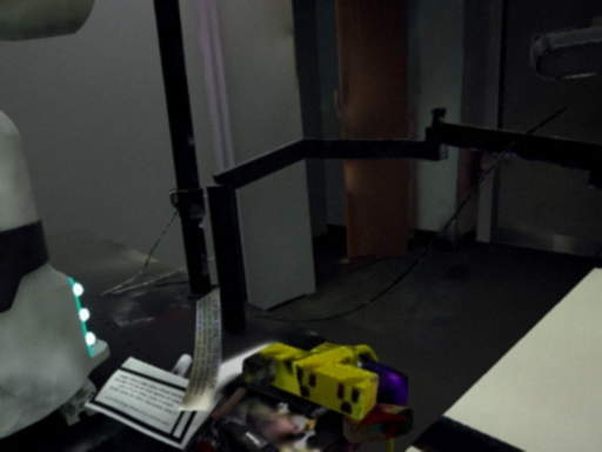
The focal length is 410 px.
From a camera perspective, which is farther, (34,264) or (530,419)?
(530,419)

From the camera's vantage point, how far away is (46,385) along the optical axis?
1.016 ft

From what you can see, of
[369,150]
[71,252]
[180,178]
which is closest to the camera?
[369,150]

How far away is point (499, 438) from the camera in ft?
1.079

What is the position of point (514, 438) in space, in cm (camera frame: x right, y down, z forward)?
(17.3, 17.2, 32.8)

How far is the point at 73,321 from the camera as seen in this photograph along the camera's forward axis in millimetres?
350

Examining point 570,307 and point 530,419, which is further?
point 570,307

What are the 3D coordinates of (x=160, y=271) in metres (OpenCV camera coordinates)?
(-0.279, 0.090, 0.805)

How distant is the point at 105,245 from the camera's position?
1042 mm

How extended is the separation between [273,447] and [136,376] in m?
0.140

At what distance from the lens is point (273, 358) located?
359mm

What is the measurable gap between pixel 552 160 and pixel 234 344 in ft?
1.330

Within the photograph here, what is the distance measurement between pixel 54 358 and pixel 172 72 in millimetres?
423

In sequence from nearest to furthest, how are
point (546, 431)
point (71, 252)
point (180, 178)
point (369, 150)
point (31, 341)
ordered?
point (31, 341), point (546, 431), point (369, 150), point (180, 178), point (71, 252)

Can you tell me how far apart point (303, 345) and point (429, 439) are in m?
0.190

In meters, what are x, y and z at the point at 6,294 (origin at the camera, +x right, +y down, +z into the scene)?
(-0.209, 0.049, 0.288)

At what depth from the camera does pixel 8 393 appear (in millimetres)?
288

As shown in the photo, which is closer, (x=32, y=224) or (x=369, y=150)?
(x=32, y=224)

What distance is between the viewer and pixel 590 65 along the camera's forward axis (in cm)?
34.7

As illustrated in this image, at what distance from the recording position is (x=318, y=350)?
0.387 metres

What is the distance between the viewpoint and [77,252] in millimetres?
989

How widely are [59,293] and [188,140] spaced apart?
33.7 centimetres

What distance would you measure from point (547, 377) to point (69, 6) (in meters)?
0.532
